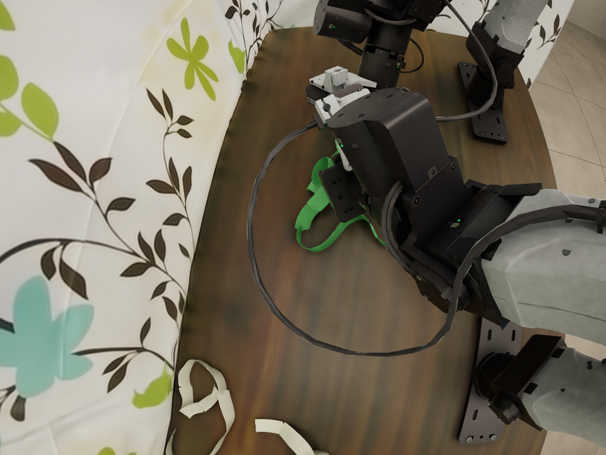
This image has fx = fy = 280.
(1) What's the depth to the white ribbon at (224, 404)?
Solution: 320 millimeters
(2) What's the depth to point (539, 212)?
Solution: 85 millimeters
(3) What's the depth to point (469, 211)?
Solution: 150 millimeters
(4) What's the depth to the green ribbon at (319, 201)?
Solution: 360 millimeters
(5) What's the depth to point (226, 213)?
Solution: 424 millimeters
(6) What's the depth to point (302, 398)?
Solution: 319 millimeters
